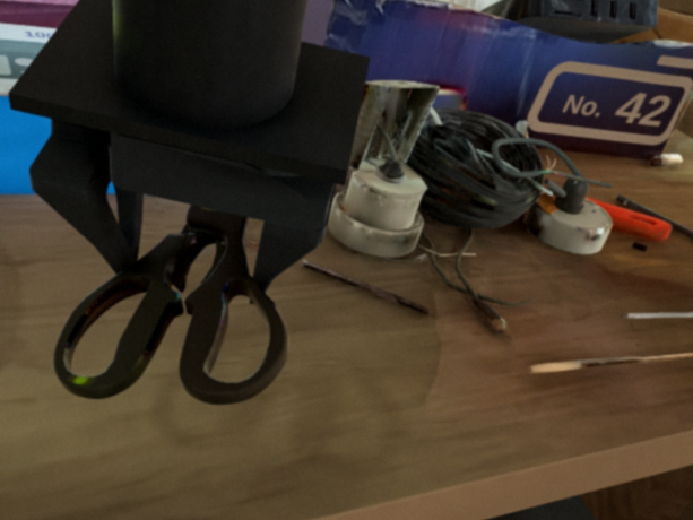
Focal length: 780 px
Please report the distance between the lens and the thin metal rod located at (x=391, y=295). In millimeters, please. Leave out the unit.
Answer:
425
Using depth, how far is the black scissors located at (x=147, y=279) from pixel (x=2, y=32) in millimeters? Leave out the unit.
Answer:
245
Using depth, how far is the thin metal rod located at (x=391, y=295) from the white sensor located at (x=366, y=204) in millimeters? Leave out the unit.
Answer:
61
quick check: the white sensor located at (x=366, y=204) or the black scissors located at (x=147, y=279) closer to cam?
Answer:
black scissors
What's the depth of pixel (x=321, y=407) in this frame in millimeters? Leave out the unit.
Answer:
343
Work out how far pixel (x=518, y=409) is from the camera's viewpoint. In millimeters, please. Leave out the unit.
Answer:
374
